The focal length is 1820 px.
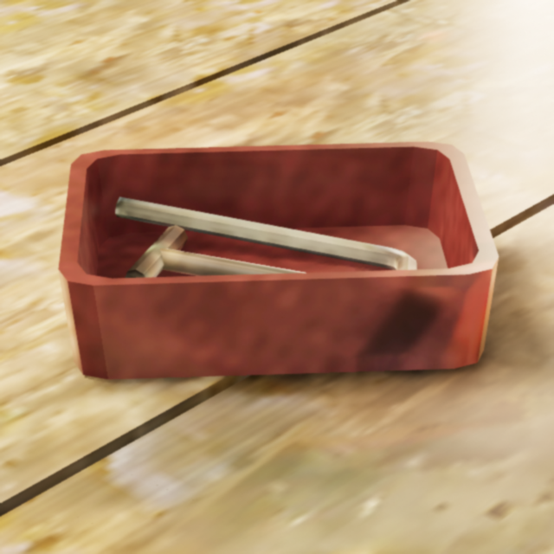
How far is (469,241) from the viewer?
1.546ft

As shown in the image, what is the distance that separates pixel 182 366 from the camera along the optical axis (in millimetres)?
457

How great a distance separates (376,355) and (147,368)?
5.8 centimetres

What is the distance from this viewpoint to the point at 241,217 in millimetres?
521

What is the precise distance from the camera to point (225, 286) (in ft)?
1.462

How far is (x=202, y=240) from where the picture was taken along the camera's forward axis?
517mm

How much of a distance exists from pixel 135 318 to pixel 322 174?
0.092 meters

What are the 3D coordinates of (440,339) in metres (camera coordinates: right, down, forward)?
(0.041, 0.016, 0.457)

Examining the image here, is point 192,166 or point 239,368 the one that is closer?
point 239,368

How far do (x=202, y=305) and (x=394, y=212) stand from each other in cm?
9.4

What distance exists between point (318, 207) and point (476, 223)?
0.208ft

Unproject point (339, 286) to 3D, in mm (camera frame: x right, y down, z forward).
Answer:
(15, 2, 447)

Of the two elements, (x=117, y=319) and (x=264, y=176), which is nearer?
(x=117, y=319)

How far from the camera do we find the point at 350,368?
460 mm

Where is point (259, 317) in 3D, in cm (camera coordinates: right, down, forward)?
(-0.4, 1.0, 45.1)

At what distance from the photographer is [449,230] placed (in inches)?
19.73

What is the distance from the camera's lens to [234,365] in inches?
18.03

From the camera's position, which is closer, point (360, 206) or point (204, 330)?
point (204, 330)

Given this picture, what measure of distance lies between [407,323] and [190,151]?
94 millimetres

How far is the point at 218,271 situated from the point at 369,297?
0.058 m

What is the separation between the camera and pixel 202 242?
0.515 metres
